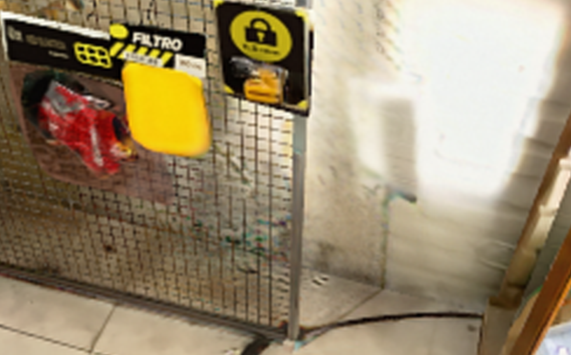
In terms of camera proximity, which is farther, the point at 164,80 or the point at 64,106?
the point at 64,106

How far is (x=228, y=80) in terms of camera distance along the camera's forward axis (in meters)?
1.054

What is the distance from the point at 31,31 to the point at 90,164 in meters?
0.255

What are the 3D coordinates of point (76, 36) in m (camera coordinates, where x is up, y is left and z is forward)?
(0.212, 0.313, 1.080)

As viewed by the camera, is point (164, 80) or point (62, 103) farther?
point (62, 103)

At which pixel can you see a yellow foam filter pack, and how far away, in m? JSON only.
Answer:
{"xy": [167, 75], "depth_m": 1.070}

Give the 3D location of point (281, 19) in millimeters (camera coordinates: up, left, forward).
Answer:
(209, 4, 942)

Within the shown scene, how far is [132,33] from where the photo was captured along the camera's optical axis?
1.041 metres

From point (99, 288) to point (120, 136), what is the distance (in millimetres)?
483

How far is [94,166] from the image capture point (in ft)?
4.081

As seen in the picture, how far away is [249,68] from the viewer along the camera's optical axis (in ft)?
3.295

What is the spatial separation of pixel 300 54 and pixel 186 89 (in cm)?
20.3

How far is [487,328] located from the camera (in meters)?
1.362

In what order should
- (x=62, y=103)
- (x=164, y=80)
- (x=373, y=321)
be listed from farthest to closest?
1. (x=373, y=321)
2. (x=62, y=103)
3. (x=164, y=80)

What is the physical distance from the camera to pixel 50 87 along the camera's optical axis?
1146 millimetres

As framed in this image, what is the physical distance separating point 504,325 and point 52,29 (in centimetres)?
96.5

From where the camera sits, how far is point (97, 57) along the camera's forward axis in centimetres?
109.7

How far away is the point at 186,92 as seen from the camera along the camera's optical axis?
1083mm
